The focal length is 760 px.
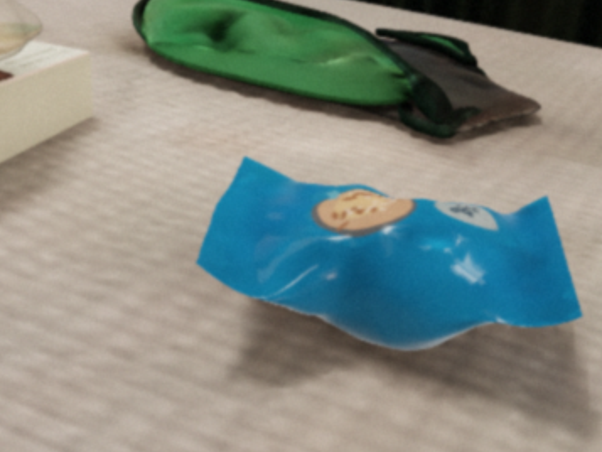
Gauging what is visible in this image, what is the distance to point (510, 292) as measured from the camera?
171 millimetres

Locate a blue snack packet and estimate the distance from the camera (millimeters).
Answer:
[353, 248], 180 millimeters

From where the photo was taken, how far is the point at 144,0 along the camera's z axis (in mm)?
466

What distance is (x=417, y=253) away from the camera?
0.571ft

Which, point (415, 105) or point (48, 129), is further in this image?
point (415, 105)

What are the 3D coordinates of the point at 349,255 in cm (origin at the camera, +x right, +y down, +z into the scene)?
(1.2, 0.7, 18.0)

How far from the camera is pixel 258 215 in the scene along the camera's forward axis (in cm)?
19.8

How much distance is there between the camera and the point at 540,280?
0.583ft

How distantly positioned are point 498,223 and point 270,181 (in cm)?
6.9

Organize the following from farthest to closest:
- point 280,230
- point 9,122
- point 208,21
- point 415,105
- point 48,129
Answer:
point 208,21
point 415,105
point 48,129
point 9,122
point 280,230

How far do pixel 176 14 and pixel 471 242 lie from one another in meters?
0.312

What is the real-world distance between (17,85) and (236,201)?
0.407 ft

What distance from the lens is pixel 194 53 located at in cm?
40.9

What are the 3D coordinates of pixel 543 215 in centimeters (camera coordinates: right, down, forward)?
(6.9, -0.3, 20.8)

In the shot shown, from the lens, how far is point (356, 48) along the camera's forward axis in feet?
1.396

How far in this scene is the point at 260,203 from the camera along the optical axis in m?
0.205

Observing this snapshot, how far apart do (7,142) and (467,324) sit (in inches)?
7.40

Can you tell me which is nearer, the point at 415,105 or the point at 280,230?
the point at 280,230
